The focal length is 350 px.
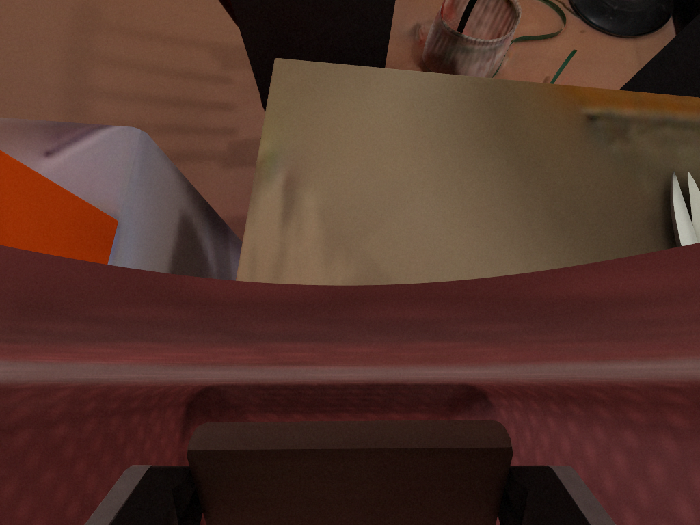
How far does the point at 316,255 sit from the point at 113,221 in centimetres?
19.6

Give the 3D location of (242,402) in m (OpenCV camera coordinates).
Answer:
(-0.065, 0.085, 0.211)

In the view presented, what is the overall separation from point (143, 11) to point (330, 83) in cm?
137.5

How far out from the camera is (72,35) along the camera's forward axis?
3.853 feet

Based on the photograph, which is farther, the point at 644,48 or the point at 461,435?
the point at 644,48

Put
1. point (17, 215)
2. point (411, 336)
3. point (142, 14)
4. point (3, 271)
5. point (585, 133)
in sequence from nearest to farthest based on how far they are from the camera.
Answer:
point (3, 271)
point (411, 336)
point (17, 215)
point (585, 133)
point (142, 14)

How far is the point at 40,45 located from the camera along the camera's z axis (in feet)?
3.807

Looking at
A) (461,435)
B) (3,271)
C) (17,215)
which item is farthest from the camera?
(17,215)

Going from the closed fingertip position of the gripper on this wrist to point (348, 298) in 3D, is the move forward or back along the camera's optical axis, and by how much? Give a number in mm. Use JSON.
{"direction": "back", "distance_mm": 64}

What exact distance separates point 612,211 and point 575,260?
0.051 meters

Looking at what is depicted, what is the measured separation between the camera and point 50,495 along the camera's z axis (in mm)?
121

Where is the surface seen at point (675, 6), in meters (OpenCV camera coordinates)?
(1.184, -0.933, 1.265)

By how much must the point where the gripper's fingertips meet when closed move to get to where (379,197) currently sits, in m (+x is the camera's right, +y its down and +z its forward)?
(0.021, -0.101, 0.169)

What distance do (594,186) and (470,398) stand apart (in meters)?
0.184

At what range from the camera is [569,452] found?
0.491ft

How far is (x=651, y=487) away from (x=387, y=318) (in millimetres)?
147

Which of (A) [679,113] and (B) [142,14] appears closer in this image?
(A) [679,113]

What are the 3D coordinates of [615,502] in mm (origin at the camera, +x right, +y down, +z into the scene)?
(97, 88, 127)

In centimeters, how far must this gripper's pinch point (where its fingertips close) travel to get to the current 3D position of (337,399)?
13.2

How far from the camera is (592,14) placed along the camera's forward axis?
48.51 inches

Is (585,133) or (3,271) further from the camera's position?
(585,133)

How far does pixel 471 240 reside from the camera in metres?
0.247

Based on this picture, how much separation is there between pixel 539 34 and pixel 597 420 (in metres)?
1.508

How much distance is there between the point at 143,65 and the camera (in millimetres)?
1151

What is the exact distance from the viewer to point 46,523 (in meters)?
0.119

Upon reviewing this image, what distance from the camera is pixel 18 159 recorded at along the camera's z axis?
12.79 inches

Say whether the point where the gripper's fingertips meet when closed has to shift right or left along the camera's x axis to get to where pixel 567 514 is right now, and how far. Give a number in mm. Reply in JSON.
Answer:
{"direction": "right", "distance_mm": 42}
